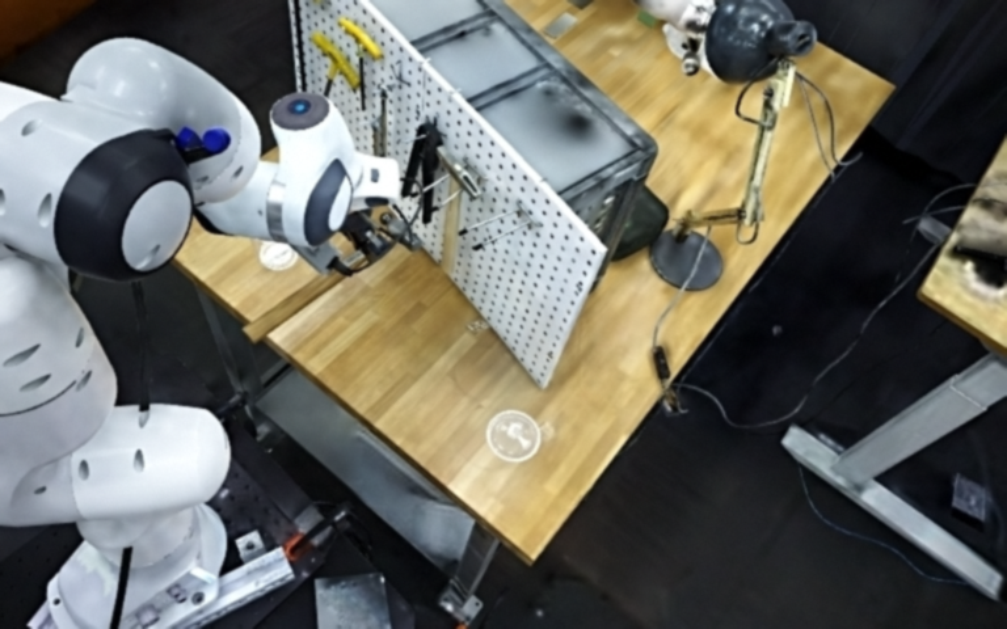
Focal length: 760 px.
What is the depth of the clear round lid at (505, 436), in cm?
128.5
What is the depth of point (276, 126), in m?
0.884
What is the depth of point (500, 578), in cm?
188.2
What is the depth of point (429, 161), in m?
1.216
